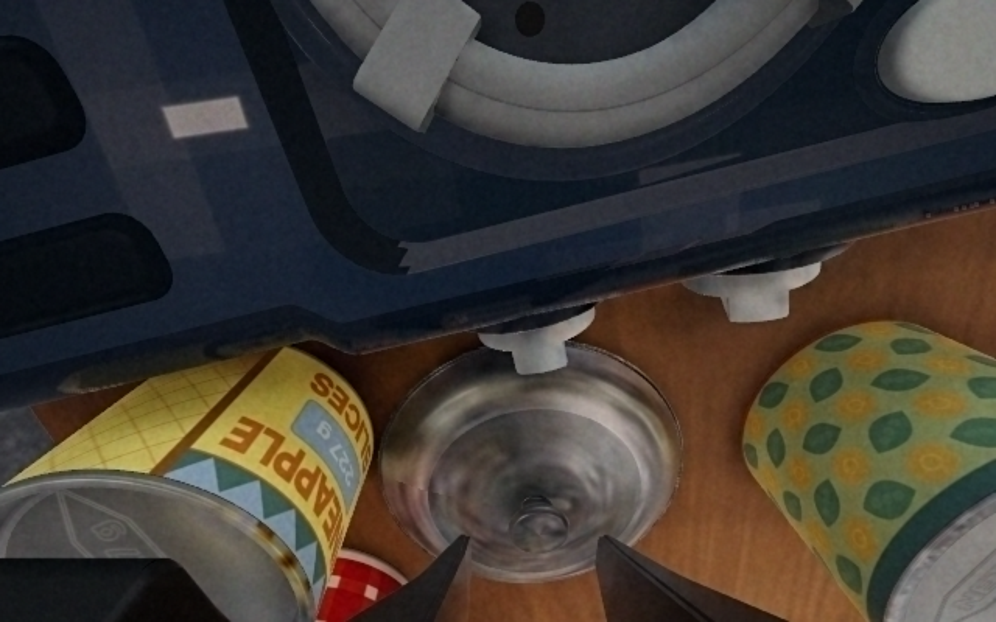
Prompt: Say whether the arm needs to shift left or right to align with the surface at (607, 347).
Response: Right

Prompt: how much to nudge the hand left or right for the surface at (785, 331)
Roughly is fine.
Response: Right by 7 cm

Prompt: What vertical correction in the tool frame aligns the tool tip with the surface at (607, 347)? Roughly is fine.
Response: Up by 4 cm

Prompt: I want to know the distance between the gripper fingertips and the surface at (746, 582). Roughly is fine.
Response: 10 cm

Prompt: How far should I advance the hand so its fingertips are level with the surface at (785, 331)? Roughly is fine.
Response: 3 cm

Prompt: Ignoring left-right and up-down, how far ahead of the fingers along the approach axis is the surface at (607, 347)? Roughly is fine.
Response: 3 cm

Prompt: Does pointing the jaws straight at the surface at (785, 331) require an upward or a downward shift in the gripper camera image?
Response: Up

